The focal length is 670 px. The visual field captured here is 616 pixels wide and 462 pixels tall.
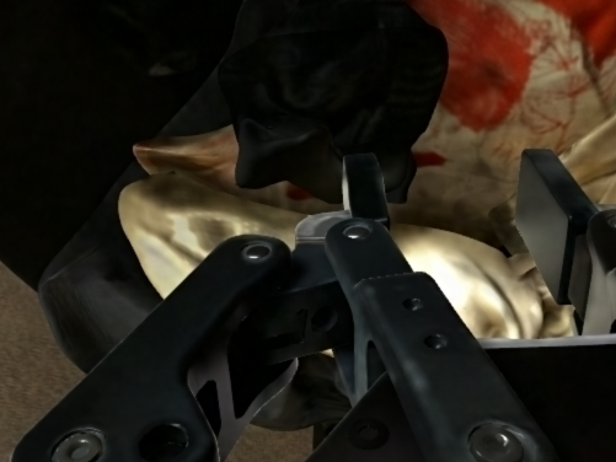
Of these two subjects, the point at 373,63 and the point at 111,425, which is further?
the point at 373,63

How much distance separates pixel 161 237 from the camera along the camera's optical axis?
0.27 metres

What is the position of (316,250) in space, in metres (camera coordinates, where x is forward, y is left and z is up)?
(0.129, -0.002, -0.004)

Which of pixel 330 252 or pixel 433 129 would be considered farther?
pixel 433 129

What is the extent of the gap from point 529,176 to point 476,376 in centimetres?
8.7

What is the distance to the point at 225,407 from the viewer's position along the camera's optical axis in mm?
108

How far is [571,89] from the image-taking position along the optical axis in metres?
0.26

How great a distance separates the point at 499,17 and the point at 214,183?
0.450 ft

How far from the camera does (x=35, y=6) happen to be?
1.129ft

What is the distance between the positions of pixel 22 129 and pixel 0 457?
95.8cm

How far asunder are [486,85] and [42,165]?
0.26 metres

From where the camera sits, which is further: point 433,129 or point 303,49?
point 433,129

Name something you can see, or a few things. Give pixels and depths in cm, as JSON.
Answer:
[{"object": "dark crumpled cloth", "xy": [317, 60], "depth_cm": 23.1}]

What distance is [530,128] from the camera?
0.26 meters

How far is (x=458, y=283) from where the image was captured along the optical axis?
0.851 feet

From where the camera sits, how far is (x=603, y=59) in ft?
0.84

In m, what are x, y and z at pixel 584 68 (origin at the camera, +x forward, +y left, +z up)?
(0.251, -0.107, 0.063)

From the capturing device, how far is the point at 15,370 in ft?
3.50
